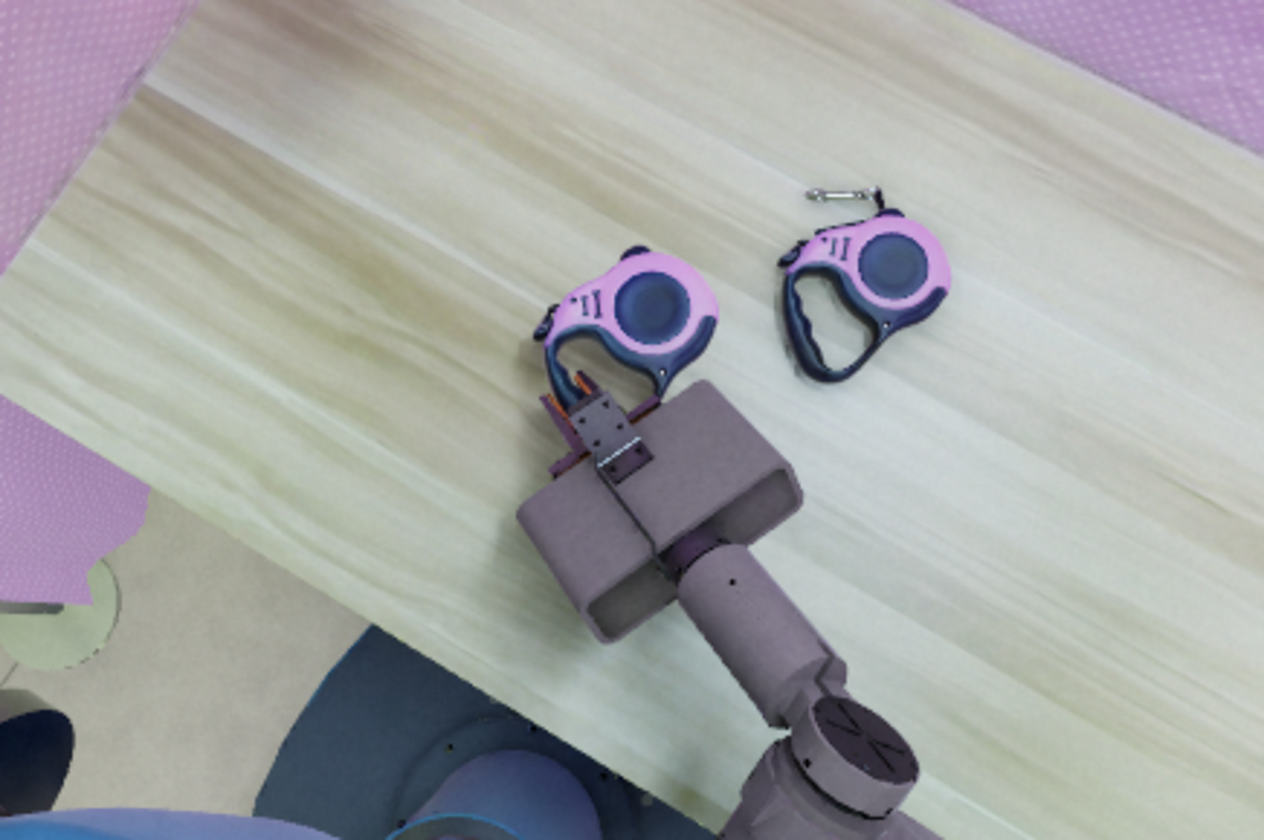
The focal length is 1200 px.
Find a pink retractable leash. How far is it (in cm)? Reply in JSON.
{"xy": [642, 317], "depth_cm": 74.9}
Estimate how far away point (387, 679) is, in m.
1.25
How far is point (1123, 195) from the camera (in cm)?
85.6
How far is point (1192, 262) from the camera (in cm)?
84.4
